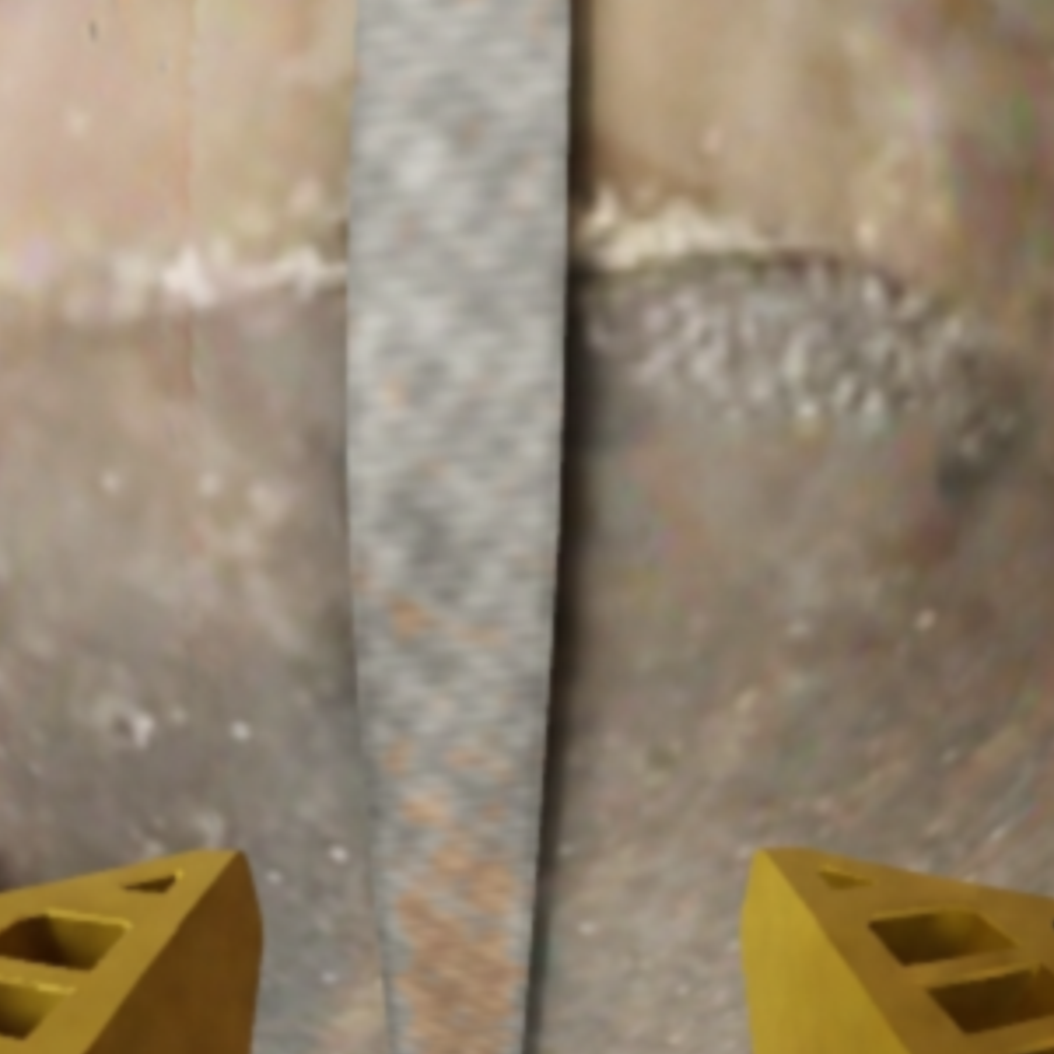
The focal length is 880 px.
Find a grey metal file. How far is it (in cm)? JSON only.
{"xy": [449, 495], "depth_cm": 10.3}
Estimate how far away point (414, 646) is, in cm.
11.1
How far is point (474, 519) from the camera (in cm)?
10.4
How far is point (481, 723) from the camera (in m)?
0.115
